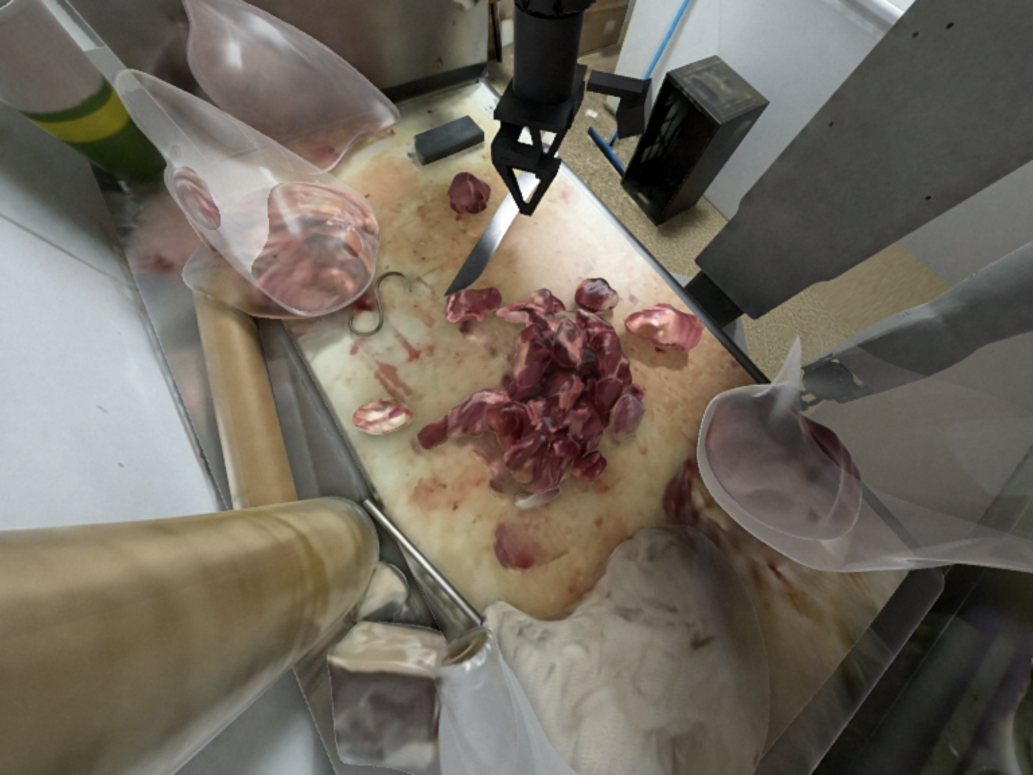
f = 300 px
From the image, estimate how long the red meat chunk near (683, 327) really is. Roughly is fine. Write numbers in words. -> Nine centimetres
